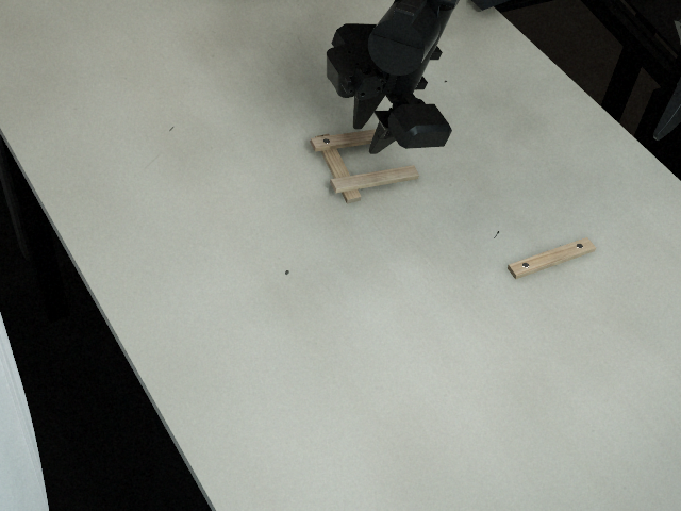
Question: When you look at this picture and think about how far things are from the camera, which would you say is nearer, the spot at column 73, row 283 or the spot at column 592, row 182? Format: JSON
Answer: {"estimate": "spot at column 592, row 182"}

Question: Is the plain wooden stick seen at column 393, row 174 less than 700 mm away from where the picture was taken? Format: JSON
Answer: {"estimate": false}

Question: Going by depth from the camera, is the spot at column 568, row 162 the nearer one relative to the spot at column 130, row 454? Format: JSON
Answer: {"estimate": true}

Question: Tell me the distance between the camera and the spot at column 555, row 314. I need it in millimetres. Format: JSON
Answer: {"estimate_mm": 1062}

Question: What is the distance between the camera and the spot at column 171, row 181 (millimetres)? Format: JSON
Answer: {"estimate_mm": 1139}

Question: Find the depth of the spot at column 529, row 320. I need it in millimetres. Format: JSON
Answer: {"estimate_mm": 1053}

